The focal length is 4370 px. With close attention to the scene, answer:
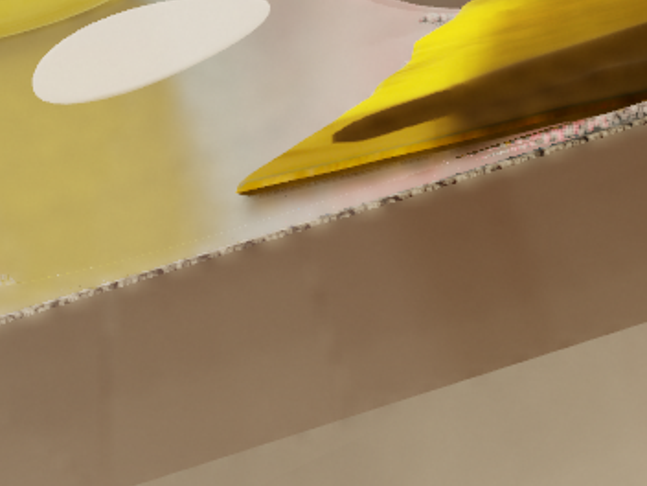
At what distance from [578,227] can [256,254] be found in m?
0.049

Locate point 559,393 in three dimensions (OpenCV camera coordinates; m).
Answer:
(0.038, 0.024, 0.694)

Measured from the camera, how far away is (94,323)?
0.644 meters

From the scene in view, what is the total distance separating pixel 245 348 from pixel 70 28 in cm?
28.8

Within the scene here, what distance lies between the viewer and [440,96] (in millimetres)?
730

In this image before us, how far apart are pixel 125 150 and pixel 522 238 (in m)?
0.145

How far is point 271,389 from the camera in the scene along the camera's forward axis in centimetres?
65.0

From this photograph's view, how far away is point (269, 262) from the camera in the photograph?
64.7 centimetres

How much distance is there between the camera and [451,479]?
27.31 inches

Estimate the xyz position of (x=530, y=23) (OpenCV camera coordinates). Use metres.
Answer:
(0.037, -0.039, 0.778)

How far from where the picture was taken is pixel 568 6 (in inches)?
30.82

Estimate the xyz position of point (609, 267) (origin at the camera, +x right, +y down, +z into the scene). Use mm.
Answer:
(43, 4, 656)

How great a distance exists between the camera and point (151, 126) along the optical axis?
0.797 m

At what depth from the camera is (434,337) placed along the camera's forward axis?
0.653m

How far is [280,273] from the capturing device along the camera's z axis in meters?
0.647
